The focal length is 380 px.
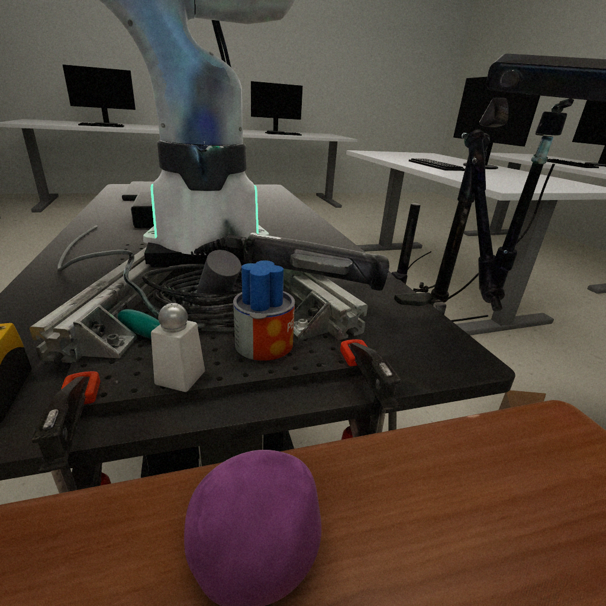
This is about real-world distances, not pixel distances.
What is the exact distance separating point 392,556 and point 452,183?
70.39 inches

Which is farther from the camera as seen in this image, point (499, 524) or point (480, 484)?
point (480, 484)

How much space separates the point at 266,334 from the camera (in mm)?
377

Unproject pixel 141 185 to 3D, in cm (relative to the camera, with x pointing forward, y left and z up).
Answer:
(118.7, 51.0, 37.1)

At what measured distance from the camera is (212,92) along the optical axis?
449 mm

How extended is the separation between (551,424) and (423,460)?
116 millimetres

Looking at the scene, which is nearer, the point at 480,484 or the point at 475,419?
the point at 480,484

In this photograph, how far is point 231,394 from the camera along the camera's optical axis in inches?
14.23

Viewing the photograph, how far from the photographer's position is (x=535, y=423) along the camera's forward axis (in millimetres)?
286

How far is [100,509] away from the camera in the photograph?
0.677 feet

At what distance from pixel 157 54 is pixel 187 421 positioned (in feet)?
1.327

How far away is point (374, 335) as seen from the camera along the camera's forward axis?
0.473 m

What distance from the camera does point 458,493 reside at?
0.229 metres

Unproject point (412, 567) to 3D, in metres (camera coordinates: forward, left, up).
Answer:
(0.190, -0.055, -0.133)

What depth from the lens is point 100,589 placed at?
0.173 meters

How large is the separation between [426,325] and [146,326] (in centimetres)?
35.0

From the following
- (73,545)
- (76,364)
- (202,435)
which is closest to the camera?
(73,545)
